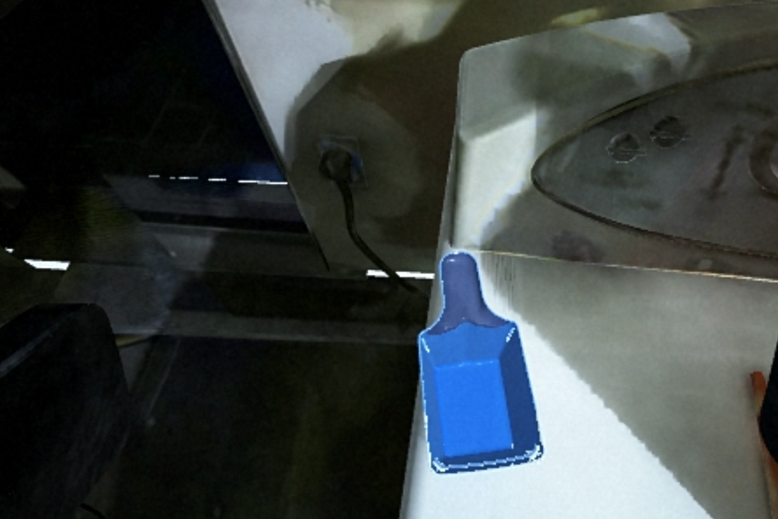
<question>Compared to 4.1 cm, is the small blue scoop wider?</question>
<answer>Yes</answer>
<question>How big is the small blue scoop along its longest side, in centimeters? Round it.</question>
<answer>Approx. 13 cm</answer>
